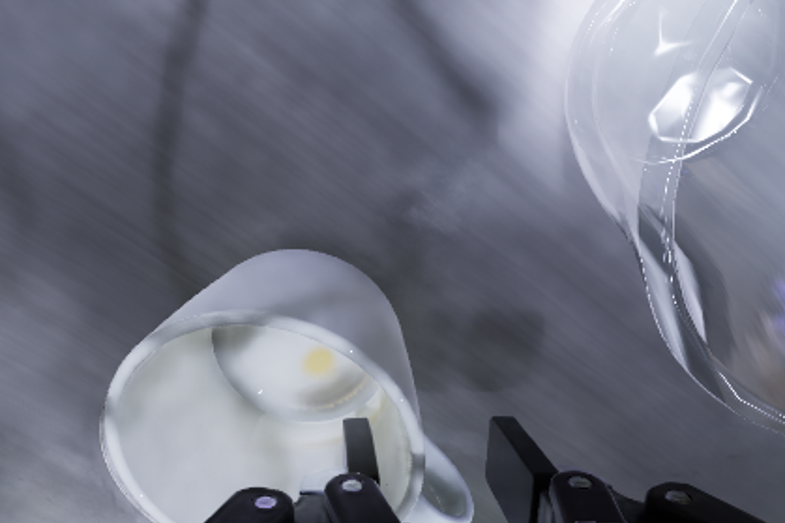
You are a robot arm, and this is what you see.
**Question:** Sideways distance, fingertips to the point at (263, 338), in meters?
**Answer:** Left: 0.053m

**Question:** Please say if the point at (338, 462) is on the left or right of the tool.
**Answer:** Left

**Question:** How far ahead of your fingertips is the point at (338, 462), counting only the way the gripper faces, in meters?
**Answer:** 0.031m

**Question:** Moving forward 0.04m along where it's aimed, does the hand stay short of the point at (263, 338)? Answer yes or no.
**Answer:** Yes

